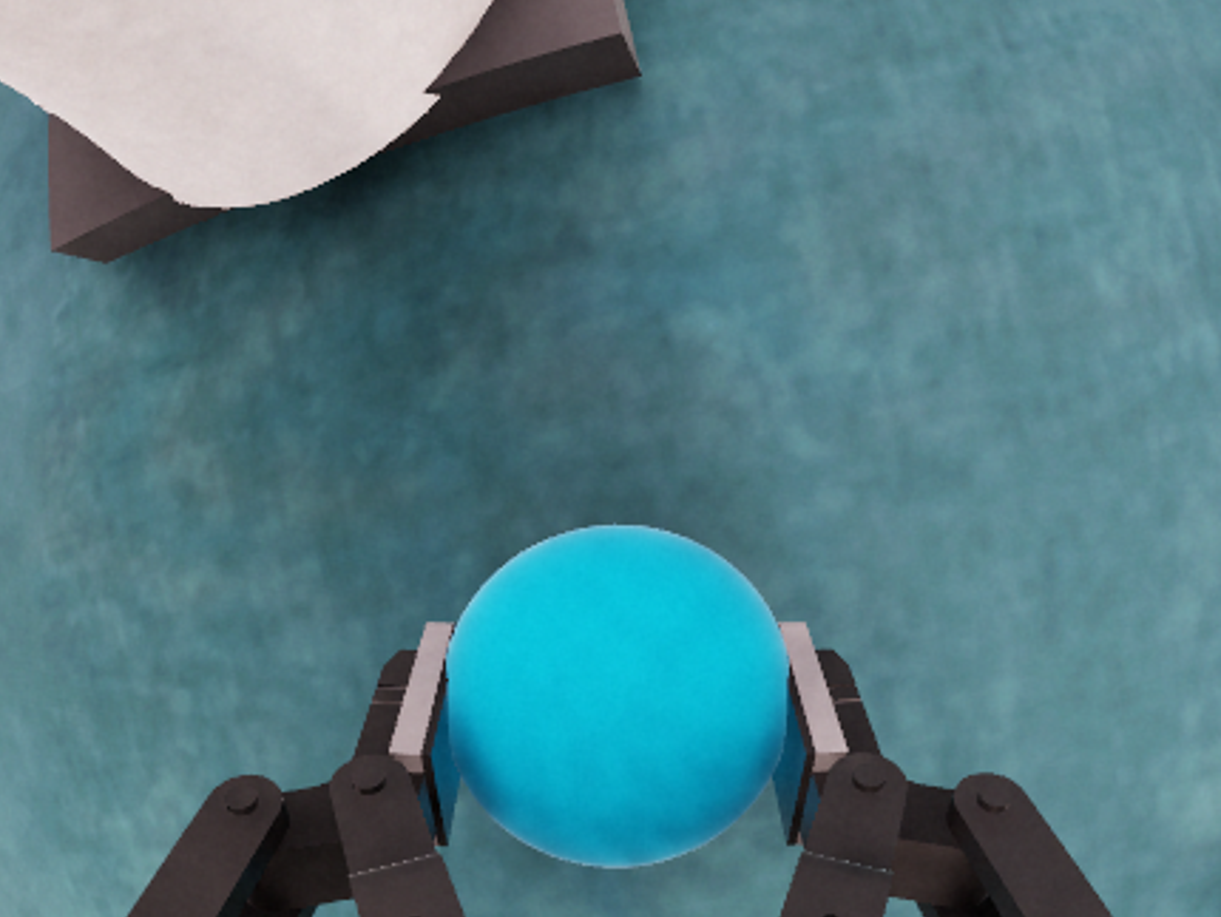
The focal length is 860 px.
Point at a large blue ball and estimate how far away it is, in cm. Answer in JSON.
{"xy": [634, 699], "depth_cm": 12.0}
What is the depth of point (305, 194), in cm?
21.5
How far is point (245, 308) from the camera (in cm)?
22.0
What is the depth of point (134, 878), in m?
0.242
